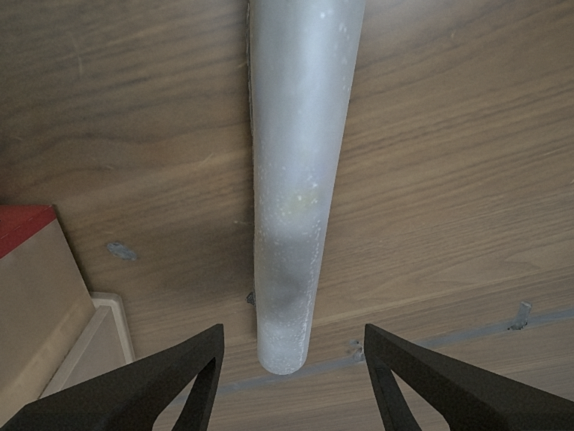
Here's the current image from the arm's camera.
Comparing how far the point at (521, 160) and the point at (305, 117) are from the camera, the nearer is the point at (305, 117).
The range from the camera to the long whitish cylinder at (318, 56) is 10.4 centimeters.
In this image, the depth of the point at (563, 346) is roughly 30.8 centimeters.
